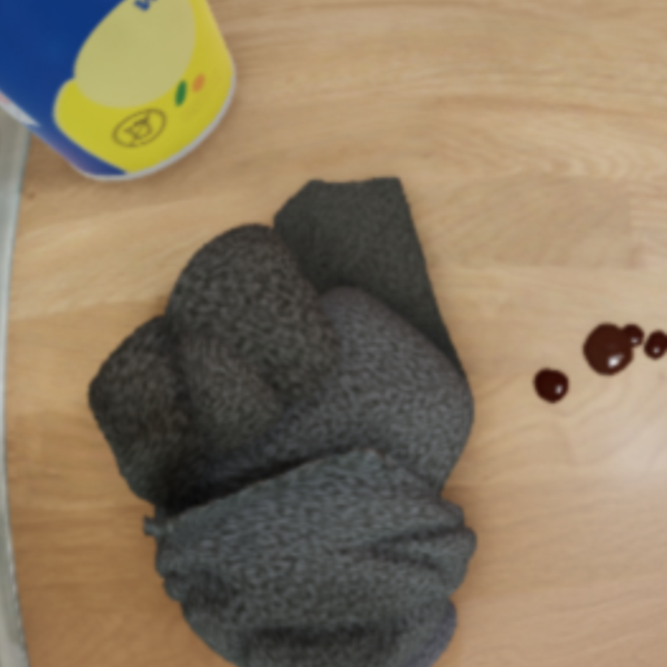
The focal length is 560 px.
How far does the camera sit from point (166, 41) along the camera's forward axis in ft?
0.691

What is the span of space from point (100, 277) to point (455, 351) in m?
0.180

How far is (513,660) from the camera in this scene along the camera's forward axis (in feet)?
0.710

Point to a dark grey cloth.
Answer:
(272,526)

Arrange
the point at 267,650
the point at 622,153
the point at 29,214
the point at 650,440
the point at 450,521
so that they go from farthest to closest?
the point at 29,214 > the point at 622,153 > the point at 650,440 > the point at 450,521 > the point at 267,650

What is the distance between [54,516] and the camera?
0.251 m

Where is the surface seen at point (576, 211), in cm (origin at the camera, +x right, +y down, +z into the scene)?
(11.8, -6.5, 26.0)

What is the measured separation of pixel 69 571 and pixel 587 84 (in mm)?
377

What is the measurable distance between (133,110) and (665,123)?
10.74 inches

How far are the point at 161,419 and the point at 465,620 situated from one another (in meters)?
0.161

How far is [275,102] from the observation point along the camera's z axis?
286 millimetres

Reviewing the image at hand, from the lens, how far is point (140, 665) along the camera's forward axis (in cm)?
23.1

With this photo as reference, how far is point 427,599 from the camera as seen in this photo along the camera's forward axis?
8.10 inches

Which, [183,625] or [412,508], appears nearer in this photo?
[412,508]

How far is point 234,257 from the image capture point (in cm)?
20.9

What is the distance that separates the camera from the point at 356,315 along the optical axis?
225 mm

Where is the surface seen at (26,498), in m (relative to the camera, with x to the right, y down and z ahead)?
(-0.162, 0.077, 0.254)

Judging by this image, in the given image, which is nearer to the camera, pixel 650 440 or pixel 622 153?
pixel 650 440
